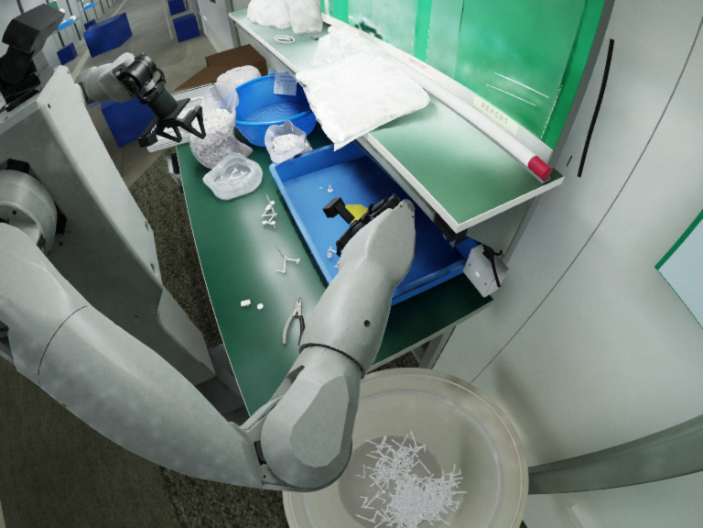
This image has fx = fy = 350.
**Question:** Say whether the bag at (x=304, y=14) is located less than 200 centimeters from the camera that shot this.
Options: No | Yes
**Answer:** Yes

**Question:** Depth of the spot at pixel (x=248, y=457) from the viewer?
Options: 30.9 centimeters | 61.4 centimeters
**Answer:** 30.9 centimeters

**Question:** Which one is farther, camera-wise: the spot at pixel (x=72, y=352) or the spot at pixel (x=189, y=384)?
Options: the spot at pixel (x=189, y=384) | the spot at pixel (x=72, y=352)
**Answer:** the spot at pixel (x=189, y=384)

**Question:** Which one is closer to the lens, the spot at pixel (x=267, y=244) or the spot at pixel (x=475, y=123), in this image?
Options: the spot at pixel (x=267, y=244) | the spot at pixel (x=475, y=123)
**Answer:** the spot at pixel (x=475, y=123)

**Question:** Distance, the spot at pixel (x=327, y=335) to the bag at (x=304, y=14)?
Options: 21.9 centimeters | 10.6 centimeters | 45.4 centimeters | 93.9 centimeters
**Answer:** 93.9 centimeters

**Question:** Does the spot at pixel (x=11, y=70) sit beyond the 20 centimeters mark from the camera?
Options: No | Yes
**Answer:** Yes

